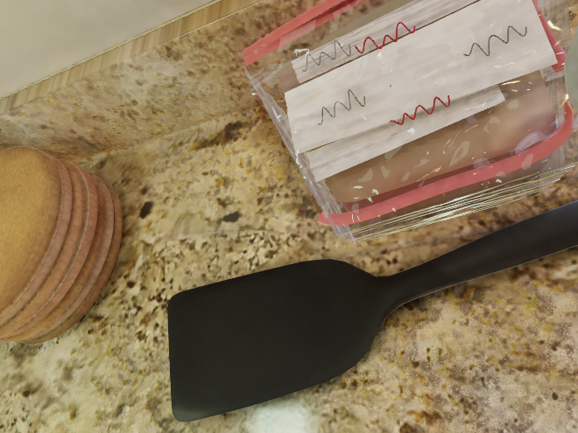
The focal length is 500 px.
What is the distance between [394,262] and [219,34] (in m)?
0.21

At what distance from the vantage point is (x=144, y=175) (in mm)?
503

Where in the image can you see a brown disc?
(10, 324)

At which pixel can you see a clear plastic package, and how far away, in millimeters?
(468, 100), 269 millimeters

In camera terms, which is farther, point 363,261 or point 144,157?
point 144,157

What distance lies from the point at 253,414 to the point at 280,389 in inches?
1.29

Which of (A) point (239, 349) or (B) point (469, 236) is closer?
(B) point (469, 236)

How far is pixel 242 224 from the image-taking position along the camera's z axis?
414 mm

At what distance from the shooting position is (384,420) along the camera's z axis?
0.30m

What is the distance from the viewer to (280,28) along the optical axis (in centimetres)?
32.3

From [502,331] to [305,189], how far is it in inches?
7.01

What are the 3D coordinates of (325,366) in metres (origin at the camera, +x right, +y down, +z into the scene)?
(0.024, 0.097, 0.323)

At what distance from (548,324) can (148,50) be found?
1.116ft

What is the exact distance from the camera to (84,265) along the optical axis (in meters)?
0.44

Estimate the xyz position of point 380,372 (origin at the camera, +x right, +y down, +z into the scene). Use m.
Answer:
(0.057, 0.097, 0.311)

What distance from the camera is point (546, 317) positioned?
276 millimetres

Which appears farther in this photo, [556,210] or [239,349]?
[239,349]

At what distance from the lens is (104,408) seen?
0.41m

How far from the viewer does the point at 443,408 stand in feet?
0.93

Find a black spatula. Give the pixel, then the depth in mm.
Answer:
(300, 327), 341 mm
